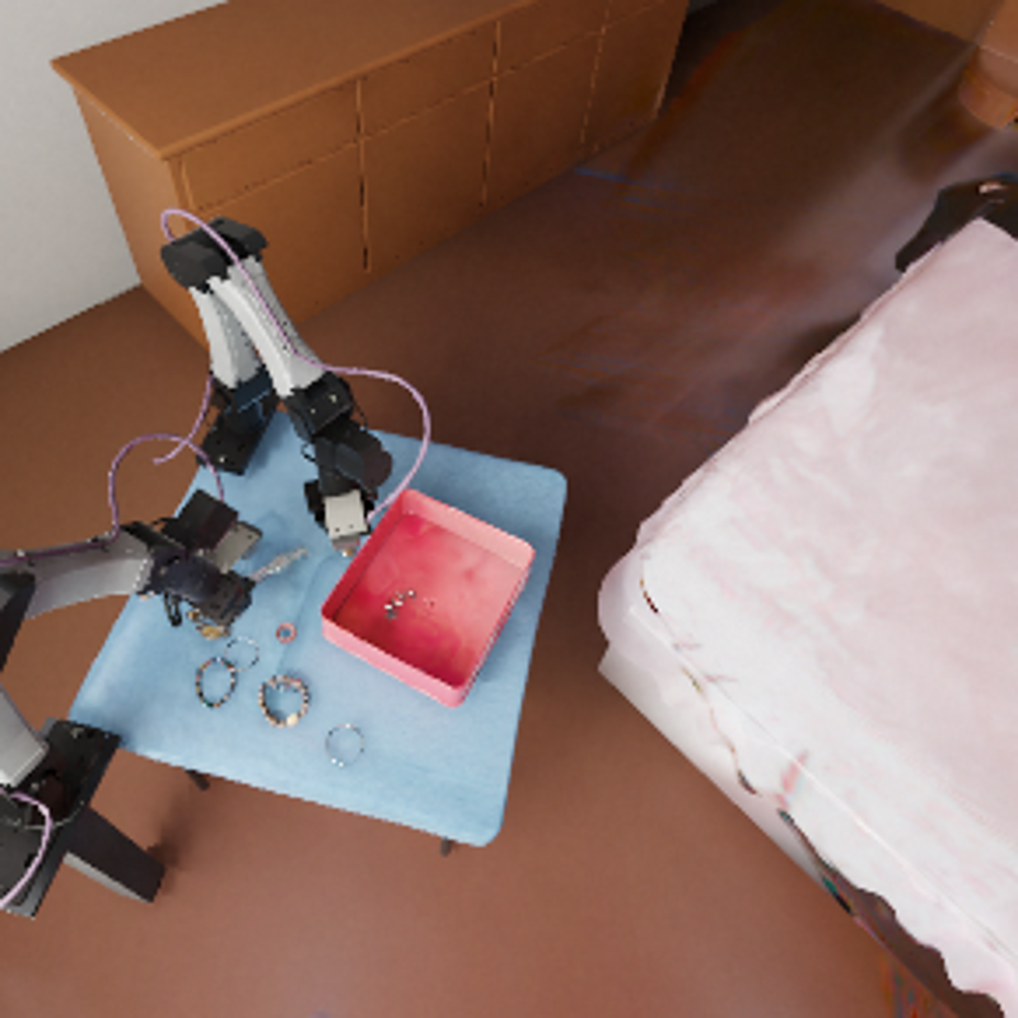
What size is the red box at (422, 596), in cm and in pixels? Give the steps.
Real span ≈ 26.5 cm
Edges: (383, 671), (466, 514)
Span in the image = √((466 − 383)² + (671 − 514)²) = 178 px
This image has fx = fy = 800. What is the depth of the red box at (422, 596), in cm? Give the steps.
Depth = focal length × real span / span in the image = 800 × 26.5 / 178 = 119.1 cm
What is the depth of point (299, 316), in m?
2.238
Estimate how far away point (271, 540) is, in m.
1.273
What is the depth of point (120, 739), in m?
1.064
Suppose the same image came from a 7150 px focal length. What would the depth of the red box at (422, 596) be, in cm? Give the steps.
Depth = focal length × real span / span in the image = 7150 × 26.5 / 178 = 1064.5 cm
